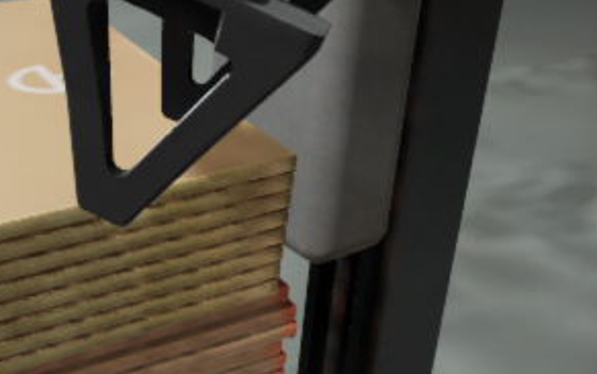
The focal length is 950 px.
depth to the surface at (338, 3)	69.6 centimeters.
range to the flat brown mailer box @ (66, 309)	34.5 centimeters.
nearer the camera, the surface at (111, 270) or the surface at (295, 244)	The surface at (111, 270).
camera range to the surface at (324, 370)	99.8 centimeters.
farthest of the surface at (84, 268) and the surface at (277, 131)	The surface at (277, 131).
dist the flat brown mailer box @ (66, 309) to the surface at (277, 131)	44.8 centimeters.
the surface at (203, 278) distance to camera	37.6 centimeters.
